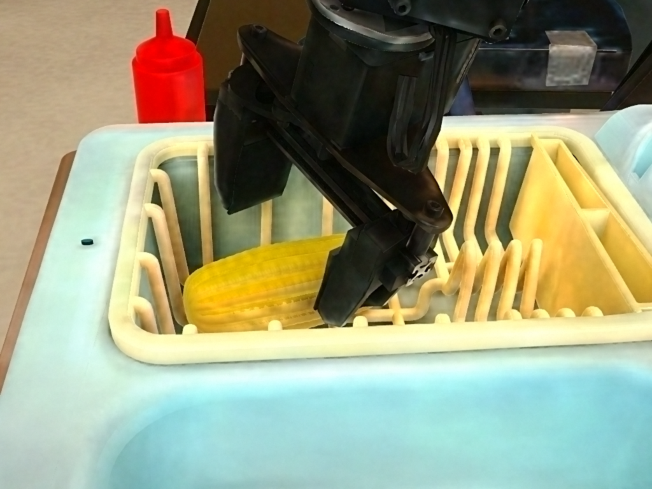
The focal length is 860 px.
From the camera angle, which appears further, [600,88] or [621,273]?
[600,88]

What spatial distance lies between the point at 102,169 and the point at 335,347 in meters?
0.141

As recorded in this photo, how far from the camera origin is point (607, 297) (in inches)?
10.91

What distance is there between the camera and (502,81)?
800mm

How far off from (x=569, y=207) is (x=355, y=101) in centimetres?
10.6

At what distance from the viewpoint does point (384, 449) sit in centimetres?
25.9

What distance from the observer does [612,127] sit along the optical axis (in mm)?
354

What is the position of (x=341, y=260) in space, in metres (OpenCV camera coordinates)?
(0.005, 0.005, 0.278)

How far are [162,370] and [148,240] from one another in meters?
0.106

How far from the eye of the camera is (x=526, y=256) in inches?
12.70

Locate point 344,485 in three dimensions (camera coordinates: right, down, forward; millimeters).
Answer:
(6, 74, 263)

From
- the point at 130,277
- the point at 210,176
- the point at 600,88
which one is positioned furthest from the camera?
the point at 600,88

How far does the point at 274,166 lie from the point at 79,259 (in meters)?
0.079

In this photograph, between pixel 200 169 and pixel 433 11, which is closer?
pixel 433 11

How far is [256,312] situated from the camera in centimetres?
30.5

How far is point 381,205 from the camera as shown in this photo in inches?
10.93

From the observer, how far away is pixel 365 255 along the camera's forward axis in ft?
0.867
